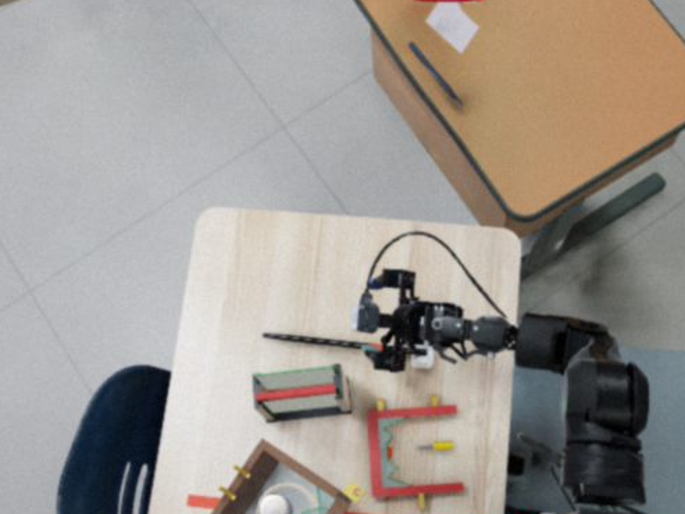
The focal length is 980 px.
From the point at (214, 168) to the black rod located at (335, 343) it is 3.5 feet.
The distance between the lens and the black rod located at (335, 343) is 5.6 feet.
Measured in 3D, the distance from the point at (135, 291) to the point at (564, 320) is 4.7 feet.
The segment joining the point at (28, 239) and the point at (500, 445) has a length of 5.0 feet.
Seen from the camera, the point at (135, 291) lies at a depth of 8.4 feet.
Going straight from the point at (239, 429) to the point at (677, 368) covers 3.4 feet.
